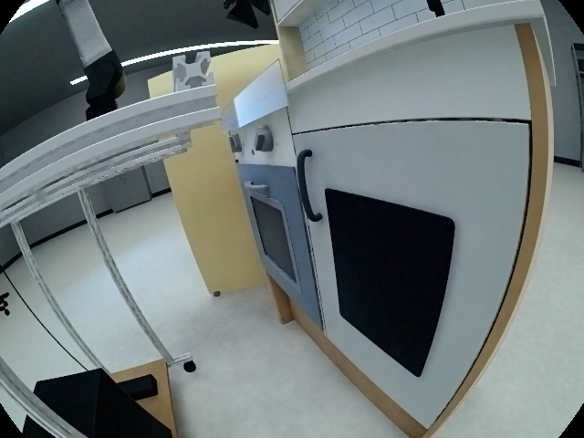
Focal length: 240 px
(1) Could you check which is nearer to the camera, the toy oven door at x=290, y=236 or the oven knob at x=262, y=135?
Solution: the oven knob
(2) Farther one, point x=173, y=332 or point x=471, y=353?
Solution: point x=173, y=332
(3) Kindly provide the distance between point x=402, y=290 and the toy oven door at x=290, y=236.
Solution: around 24 centimeters
(4) How much distance lies between point x=205, y=101 and the dishwasher door at x=443, y=243, point to point?
Solution: around 18 centimeters
(5) From point x=473, y=20, how far is the oven knob at x=262, y=135?
Solution: around 32 centimeters
